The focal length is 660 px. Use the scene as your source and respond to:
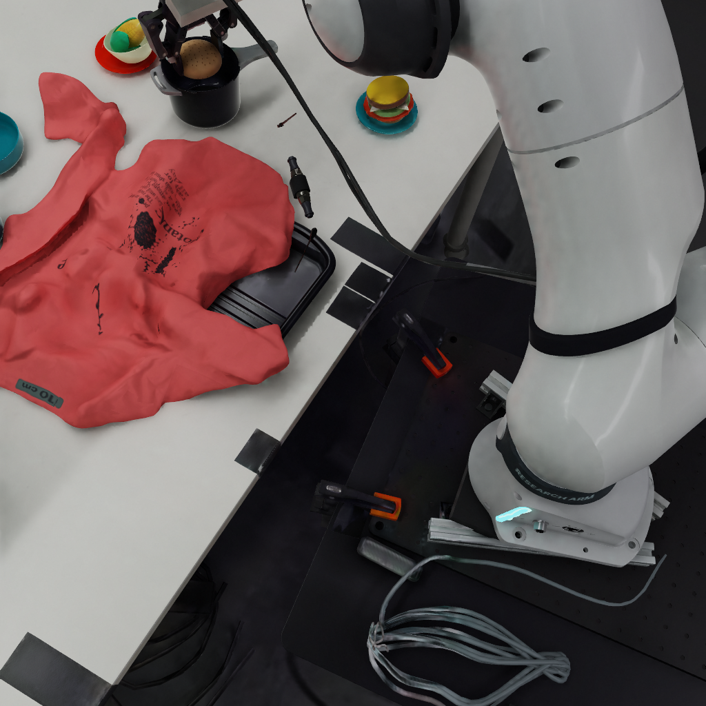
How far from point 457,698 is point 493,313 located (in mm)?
505

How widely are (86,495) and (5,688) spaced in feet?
0.699

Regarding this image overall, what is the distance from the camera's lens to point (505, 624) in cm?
78.7

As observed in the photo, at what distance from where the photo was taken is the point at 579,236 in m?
0.418

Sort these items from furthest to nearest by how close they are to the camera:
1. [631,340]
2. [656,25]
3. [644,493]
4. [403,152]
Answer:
[403,152] > [644,493] > [631,340] > [656,25]

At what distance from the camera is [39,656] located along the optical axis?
28.34 inches

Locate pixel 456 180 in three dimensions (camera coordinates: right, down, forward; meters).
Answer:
(0.160, -0.267, 1.026)

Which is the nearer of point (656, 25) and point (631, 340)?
point (656, 25)

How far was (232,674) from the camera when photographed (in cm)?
142.0

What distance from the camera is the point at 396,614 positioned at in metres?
0.785

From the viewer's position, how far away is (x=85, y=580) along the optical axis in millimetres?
754

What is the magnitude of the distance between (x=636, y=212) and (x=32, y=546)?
0.724 m

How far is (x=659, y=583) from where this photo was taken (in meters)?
0.803

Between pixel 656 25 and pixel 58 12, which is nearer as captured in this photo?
pixel 656 25

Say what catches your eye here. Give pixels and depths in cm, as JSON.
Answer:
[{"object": "toy bun", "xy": [200, 60], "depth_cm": 94.9}, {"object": "yellow disc", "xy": [391, 93], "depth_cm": 102.1}, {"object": "grey adapter", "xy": [398, 566], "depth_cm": 78.6}, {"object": "red sweatshirt", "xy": [174, 225], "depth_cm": 93.4}]

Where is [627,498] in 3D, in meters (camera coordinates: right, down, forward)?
(0.297, 0.157, 0.715)

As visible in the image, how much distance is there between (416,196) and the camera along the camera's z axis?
1.008 metres

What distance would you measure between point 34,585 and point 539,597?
1.921 feet
